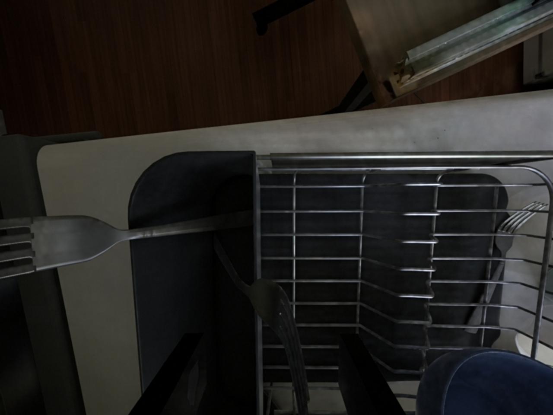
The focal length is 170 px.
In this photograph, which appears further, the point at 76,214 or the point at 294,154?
the point at 76,214

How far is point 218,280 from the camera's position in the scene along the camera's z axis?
0.689ft

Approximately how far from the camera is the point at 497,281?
20.9 cm

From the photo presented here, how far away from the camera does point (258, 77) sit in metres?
1.103

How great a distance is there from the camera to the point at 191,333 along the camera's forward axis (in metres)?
0.060

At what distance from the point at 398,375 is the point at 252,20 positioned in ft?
5.619

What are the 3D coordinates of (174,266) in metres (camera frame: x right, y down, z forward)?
(-0.088, 0.051, 0.144)

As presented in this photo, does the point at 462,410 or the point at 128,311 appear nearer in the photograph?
the point at 462,410

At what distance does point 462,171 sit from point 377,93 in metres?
0.206

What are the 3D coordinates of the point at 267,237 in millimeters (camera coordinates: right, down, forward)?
(-13, 42, 235)

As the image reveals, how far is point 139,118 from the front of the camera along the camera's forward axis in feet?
3.700

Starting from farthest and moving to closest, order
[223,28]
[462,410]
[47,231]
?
[223,28] → [462,410] → [47,231]

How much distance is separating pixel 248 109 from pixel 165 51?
2.158ft

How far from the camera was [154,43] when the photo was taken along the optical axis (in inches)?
42.96

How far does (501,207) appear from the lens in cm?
22.6

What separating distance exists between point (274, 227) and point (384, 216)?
155 mm

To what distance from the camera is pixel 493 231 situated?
0.207 metres

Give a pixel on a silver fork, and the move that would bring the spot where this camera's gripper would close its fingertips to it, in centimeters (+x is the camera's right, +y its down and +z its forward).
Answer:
(63, 235), offset (-10.5, -4.1, 1.8)
